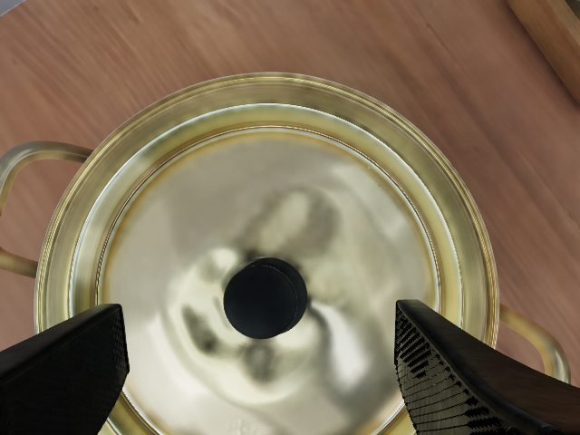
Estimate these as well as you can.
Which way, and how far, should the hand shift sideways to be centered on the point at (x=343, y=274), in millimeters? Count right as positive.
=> 26
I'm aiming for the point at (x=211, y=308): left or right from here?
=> left
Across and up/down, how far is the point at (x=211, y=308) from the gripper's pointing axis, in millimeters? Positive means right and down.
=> -22, 10
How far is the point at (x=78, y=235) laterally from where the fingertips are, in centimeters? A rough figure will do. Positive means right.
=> -7
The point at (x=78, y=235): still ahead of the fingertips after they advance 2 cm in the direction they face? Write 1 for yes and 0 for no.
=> 1
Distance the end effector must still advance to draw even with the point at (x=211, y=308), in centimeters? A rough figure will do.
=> 3
